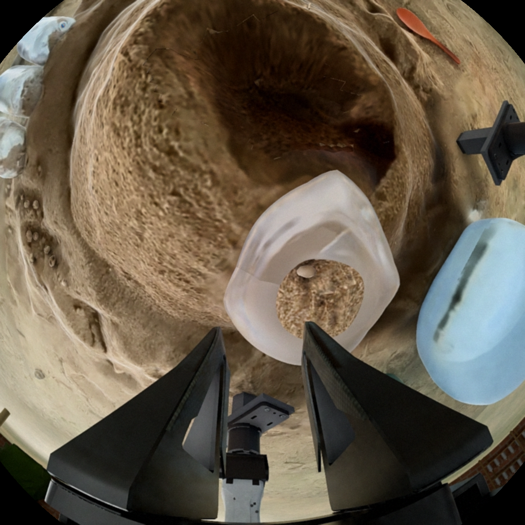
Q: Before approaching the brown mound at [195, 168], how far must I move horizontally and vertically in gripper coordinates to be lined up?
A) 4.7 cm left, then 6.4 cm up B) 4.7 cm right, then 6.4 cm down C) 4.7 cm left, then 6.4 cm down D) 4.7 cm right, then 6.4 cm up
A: A
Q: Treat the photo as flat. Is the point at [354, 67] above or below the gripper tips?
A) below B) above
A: B
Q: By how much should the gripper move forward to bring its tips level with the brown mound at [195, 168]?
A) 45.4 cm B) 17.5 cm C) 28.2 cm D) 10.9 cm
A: D
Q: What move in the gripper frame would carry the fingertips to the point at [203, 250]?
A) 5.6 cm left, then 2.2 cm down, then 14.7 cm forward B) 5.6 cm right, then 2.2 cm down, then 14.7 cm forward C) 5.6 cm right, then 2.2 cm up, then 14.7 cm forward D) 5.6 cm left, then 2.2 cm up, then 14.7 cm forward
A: A
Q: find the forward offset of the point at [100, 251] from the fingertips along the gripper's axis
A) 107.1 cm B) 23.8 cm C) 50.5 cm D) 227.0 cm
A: B
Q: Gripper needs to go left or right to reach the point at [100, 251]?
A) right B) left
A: B
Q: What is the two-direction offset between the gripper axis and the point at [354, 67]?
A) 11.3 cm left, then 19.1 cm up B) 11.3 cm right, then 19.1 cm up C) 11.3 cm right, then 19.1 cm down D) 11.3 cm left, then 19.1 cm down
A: B
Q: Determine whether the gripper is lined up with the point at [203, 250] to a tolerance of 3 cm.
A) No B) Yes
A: A
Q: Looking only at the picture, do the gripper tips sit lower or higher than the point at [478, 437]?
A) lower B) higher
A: B
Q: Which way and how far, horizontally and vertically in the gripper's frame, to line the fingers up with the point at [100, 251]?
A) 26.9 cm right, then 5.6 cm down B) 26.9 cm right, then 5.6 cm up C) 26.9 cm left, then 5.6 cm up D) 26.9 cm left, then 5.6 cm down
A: D
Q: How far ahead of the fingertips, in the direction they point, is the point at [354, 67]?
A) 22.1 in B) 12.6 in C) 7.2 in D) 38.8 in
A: C
